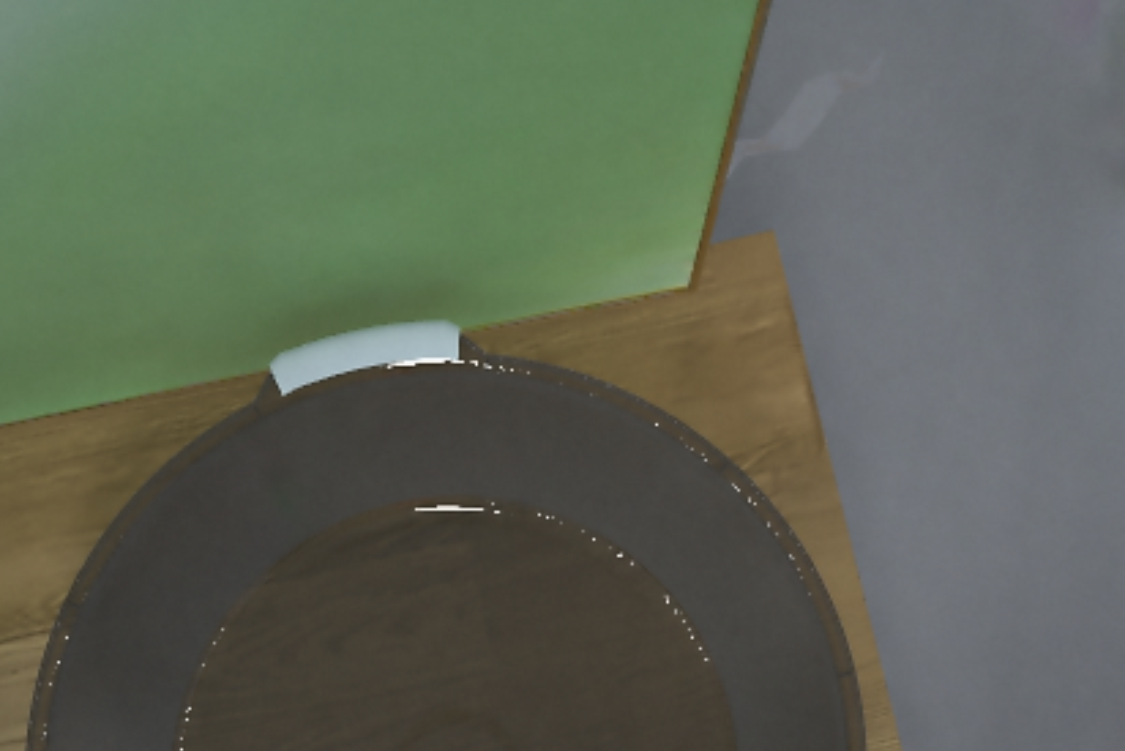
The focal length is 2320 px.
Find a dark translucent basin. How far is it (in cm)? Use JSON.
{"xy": [389, 634], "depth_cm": 118.6}
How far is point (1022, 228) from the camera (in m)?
1.995
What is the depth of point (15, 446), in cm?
119.1
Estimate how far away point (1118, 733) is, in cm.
192.6
